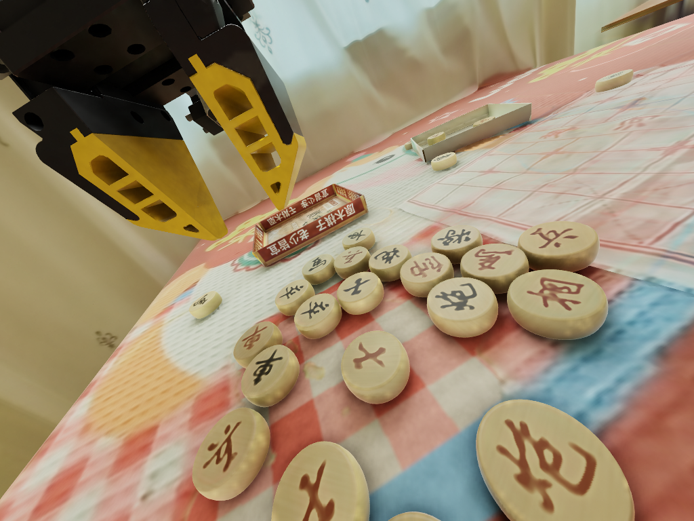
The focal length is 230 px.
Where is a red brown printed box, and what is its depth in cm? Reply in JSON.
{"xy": [288, 228], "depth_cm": 31.5}
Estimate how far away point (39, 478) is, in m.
0.125
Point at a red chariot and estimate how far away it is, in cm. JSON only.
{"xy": [255, 335], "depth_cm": 13.2}
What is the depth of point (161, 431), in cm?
11.6
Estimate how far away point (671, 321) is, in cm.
7.0
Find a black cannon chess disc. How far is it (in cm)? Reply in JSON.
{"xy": [463, 311], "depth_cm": 8.9}
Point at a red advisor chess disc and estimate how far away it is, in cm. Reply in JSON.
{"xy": [373, 370], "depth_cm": 8.5}
